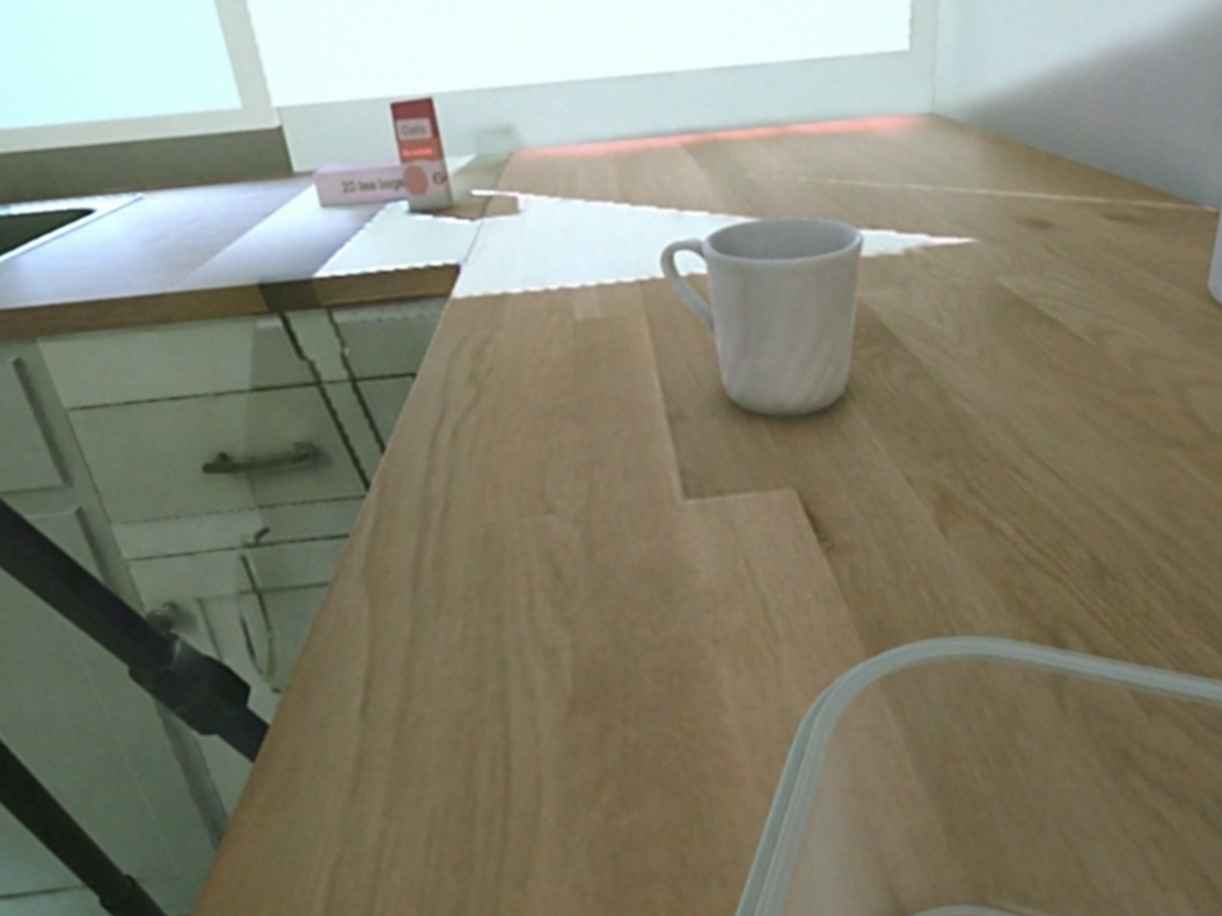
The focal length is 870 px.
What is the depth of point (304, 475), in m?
0.86
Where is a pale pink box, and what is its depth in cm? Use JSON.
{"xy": [337, 180], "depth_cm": 104.0}
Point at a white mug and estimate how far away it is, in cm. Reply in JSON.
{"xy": [789, 273], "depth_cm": 41.5}
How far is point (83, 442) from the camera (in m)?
0.83
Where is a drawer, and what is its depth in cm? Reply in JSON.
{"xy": [278, 447], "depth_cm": 84.8}
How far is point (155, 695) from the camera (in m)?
0.48
